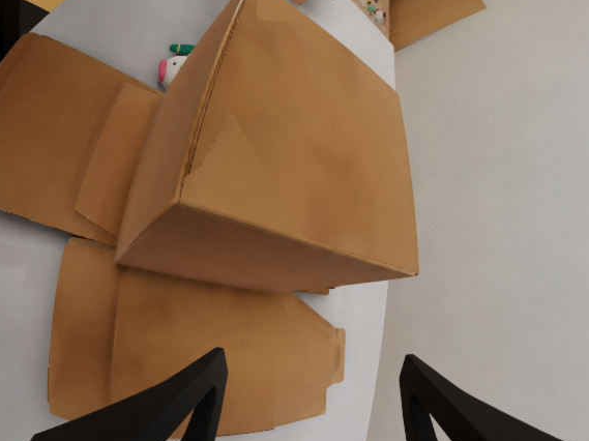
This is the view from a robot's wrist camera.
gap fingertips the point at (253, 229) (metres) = 0.055
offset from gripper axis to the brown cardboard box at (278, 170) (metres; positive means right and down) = (-0.015, -0.065)
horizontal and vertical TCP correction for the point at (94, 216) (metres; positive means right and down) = (-0.167, -0.031)
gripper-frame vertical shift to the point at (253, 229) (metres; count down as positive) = -0.046
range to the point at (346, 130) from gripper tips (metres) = 0.122
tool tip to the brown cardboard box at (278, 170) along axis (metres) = 0.040
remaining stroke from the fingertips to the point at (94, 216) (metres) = 0.094
